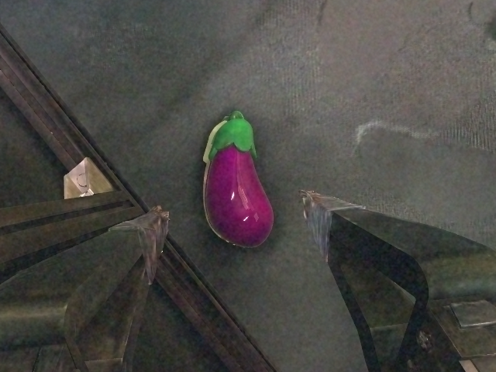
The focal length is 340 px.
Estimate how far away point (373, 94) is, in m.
0.218
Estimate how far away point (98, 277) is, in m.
0.084
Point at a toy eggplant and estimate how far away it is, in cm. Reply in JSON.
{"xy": [230, 187], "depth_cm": 19.3}
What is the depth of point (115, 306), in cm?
11.2
